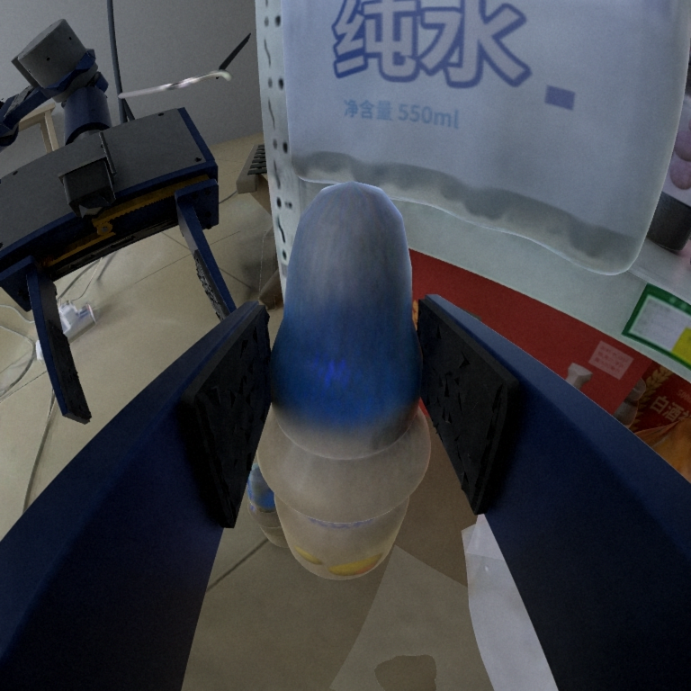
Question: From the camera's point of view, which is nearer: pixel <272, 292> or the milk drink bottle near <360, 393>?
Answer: milk drink bottle near <360, 393>

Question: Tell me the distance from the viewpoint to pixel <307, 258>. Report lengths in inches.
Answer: 2.4

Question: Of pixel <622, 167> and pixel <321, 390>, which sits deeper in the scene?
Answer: pixel <622, 167>

